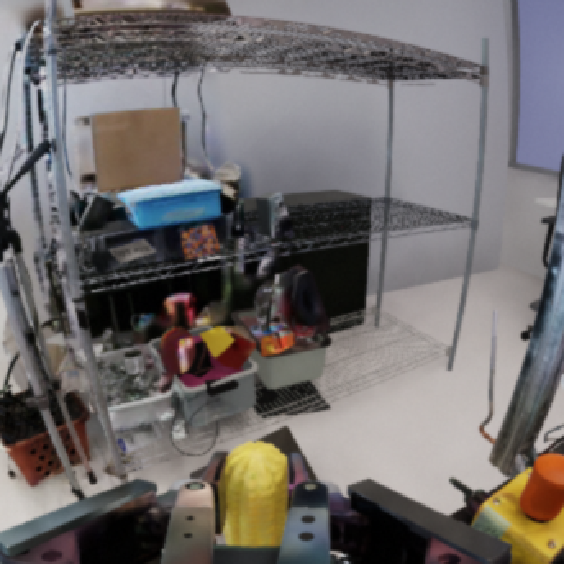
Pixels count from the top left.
Input: From the camera, how far is the yellow box at x=538, y=507 (cm)? Return JSON.
Output: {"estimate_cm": 23.0}
Input: Point x=174, y=468 — depth (cm)? Return JSON.
Output: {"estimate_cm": 131.3}
Input: Estimate depth: point x=556, y=517. Give it in cm. Return JSON.
Output: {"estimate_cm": 23.6}
Input: How much farther from the viewer is point x=546, y=515 than point x=323, y=561 (cm)? Return JSON.
Output: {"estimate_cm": 14.9}
Input: How far is it from point x=174, y=473 over to point x=546, y=515 (cm)? Return JSON.
Output: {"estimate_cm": 129.0}
Input: For point x=174, y=473 and point x=10, y=533, which is farther from the camera? Return JSON.
Output: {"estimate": "point x=174, y=473"}
Input: Estimate the camera's range to point x=15, y=510. Give it in cm. Return JSON.
Output: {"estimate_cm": 105.4}
